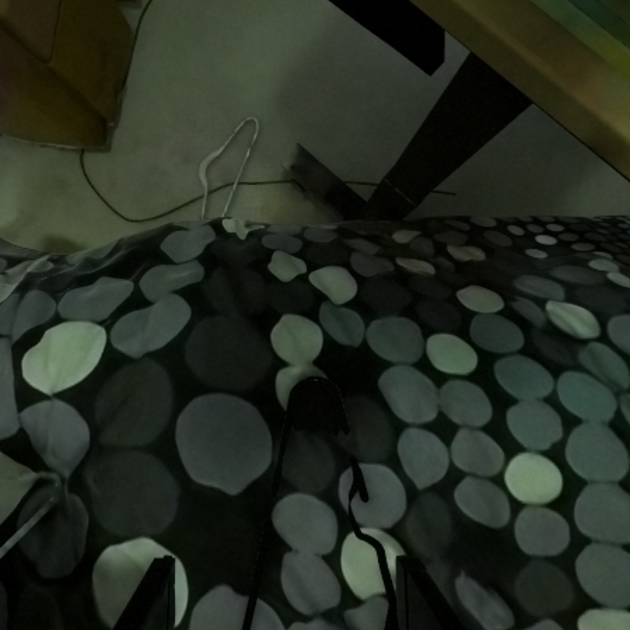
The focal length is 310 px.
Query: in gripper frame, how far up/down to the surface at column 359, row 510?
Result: 5.8 cm down
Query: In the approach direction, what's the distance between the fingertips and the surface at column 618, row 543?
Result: 14.1 cm
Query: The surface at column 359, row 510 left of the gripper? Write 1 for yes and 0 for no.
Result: 0
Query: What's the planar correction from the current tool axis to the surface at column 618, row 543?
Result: 25.5 cm right, 7.3 cm down
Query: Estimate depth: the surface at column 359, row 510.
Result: 25.6 cm
